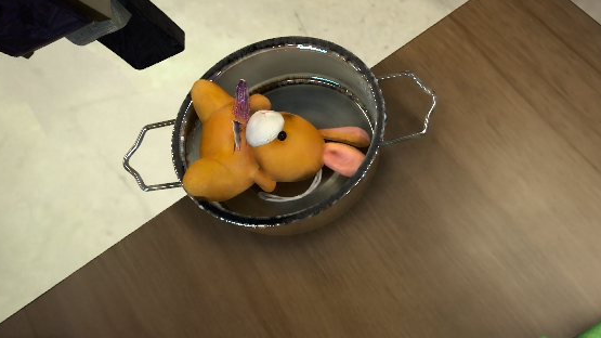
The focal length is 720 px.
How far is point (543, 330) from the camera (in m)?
0.293
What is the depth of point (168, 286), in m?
0.322
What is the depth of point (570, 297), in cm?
29.9
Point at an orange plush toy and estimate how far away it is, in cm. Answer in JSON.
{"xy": [284, 141], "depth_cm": 32.0}
